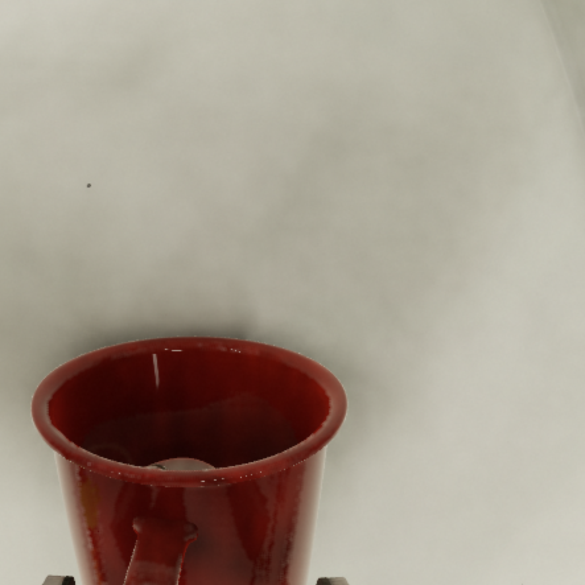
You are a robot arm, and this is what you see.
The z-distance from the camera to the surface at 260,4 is 17 cm.
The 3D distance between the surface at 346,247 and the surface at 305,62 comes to 7 cm.
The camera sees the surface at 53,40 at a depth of 16 cm.
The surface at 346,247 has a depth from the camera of 19 cm.
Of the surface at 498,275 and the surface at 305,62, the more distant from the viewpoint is the surface at 498,275.
